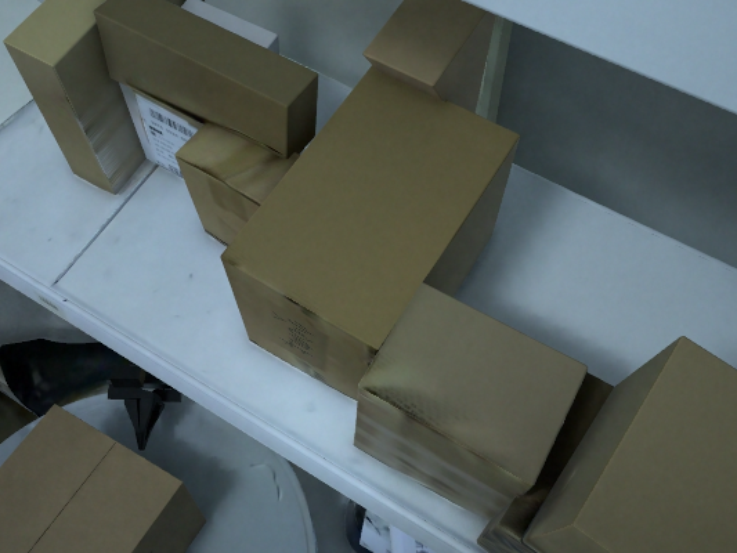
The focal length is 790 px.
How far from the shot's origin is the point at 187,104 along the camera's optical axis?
743mm

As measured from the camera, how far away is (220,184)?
723 millimetres

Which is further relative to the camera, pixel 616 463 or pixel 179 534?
pixel 179 534

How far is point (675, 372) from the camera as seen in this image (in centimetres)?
52.2

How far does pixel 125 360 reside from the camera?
1.45 meters

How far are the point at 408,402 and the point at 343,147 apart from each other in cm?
23.8

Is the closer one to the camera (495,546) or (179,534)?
(495,546)

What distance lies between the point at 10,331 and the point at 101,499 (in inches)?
10.48

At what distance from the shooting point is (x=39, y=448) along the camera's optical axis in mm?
1062

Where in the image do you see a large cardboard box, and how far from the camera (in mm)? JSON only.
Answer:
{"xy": [303, 292], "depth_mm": 631}

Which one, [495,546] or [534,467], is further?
[495,546]

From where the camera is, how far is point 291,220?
66.1cm

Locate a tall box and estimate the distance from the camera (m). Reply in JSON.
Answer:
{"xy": [69, 53], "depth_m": 0.711}

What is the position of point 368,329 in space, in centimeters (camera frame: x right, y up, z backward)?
(0.0, -4.2, -61.7)

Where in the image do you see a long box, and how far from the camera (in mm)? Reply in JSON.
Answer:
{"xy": [173, 76], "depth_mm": 723}

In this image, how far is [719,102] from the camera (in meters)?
0.26

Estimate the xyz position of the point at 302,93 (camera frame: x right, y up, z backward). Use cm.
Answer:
(-5.8, 15.9, -68.3)

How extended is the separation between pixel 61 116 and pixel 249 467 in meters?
0.66

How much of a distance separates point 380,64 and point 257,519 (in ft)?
2.53

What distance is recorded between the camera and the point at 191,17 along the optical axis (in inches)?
28.42
